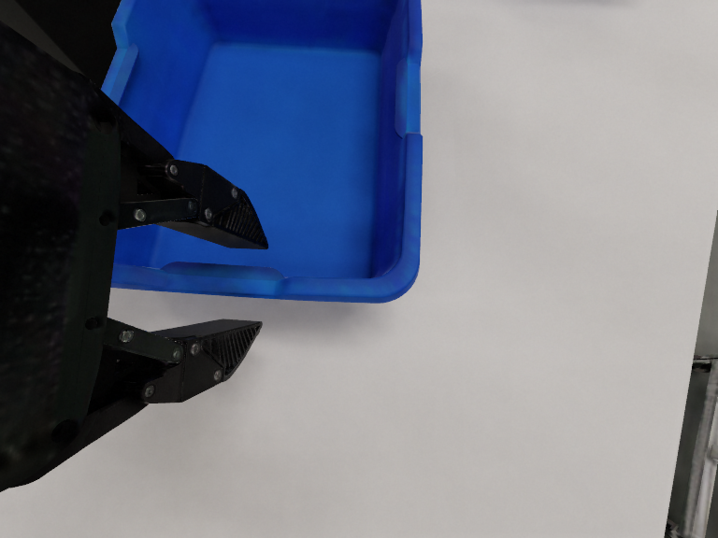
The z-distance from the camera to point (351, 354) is 238 millimetres.
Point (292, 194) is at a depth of 278 millimetres.
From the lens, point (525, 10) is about 361 millimetres away.
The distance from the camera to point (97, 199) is 67 millimetres.
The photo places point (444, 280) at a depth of 257 millimetres.
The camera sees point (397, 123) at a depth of 222 millimetres.
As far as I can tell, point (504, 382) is 233 millimetres from the camera.
